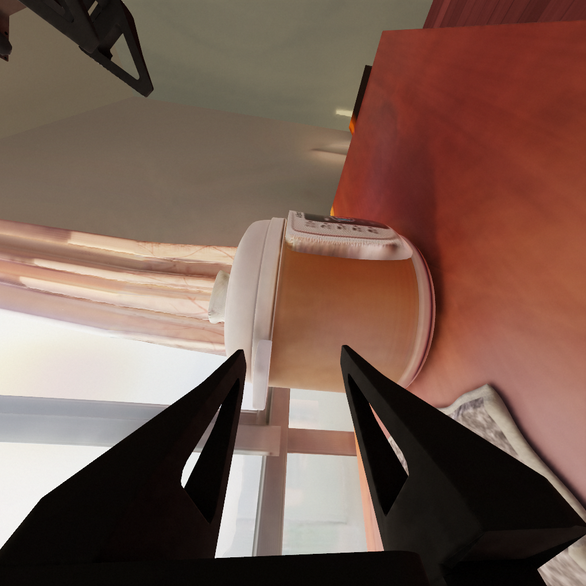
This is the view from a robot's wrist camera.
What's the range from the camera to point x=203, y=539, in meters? Its depth is about 0.062 m.
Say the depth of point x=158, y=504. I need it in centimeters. About 4.4 cm.
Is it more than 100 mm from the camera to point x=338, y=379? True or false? true
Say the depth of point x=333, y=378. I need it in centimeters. I'd say 24.1 cm.
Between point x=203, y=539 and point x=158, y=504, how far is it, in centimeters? approx 3.7 cm
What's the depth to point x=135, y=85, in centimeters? About 22.7 cm.
